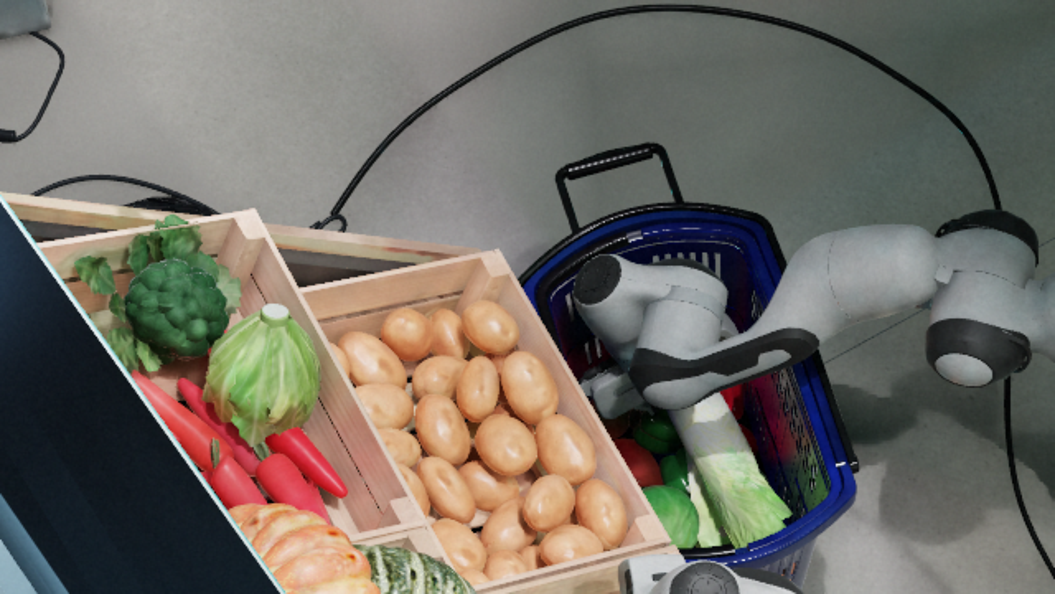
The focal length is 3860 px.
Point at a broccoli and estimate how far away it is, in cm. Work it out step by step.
Position in the image: (193, 315)
Edge pixels: (136, 236), (196, 357)
Apparent span = sqrt((196 - 136)^2 + (357 - 236)^2) = 135 px
Real span ≈ 14.8 cm
Depth = focal length * real span / apparent span = 3860 * 14.8 / 135 = 423.2 cm
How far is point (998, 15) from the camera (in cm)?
527.6
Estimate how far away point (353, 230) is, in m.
5.17
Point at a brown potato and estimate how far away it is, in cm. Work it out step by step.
Position in the image: (482, 401)
Edge pixels: (457, 389), (499, 389)
Apparent span = 499 - 457 = 42 px
Real span ≈ 5.0 cm
Depth = focal length * real span / apparent span = 3860 * 5.0 / 42 = 459.5 cm
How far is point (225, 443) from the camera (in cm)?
413.0
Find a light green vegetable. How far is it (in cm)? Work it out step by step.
Position in the image: (254, 355)
Edge pixels: (227, 331), (302, 425)
Apparent span = sqrt((302 - 227)^2 + (425 - 331)^2) = 120 px
Real span ≈ 13.0 cm
Depth = focal length * real span / apparent span = 3860 * 13.0 / 120 = 418.2 cm
